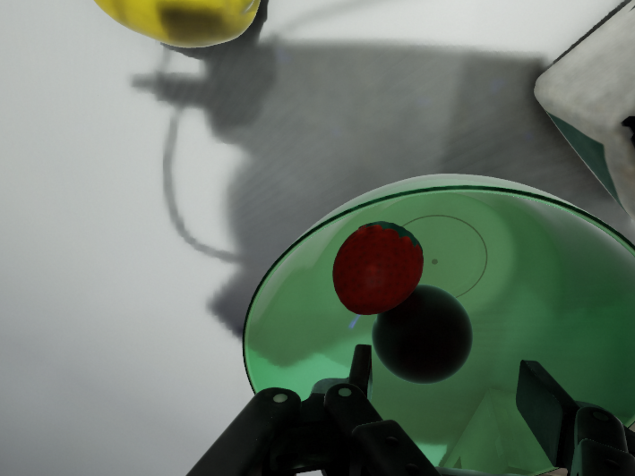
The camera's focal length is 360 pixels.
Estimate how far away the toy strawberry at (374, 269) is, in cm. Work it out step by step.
Actual size ≈ 4.7 cm
Edges: (342, 302), (411, 233)
Apparent size = √((411 − 342)² + (302 − 233)²) = 98 px
Depth = focal length × actual size / apparent size = 360 × 4.7 / 98 = 17.3 cm
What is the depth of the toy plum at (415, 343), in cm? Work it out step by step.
Actual size ≈ 5.0 cm
Edges: (385, 367), (464, 308)
Apparent size = √((464 − 385)² + (367 − 308)²) = 99 px
Depth = focal length × actual size / apparent size = 360 × 5.0 / 99 = 18.2 cm
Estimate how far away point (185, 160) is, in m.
0.19
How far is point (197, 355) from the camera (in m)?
0.27
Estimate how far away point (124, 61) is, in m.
0.17
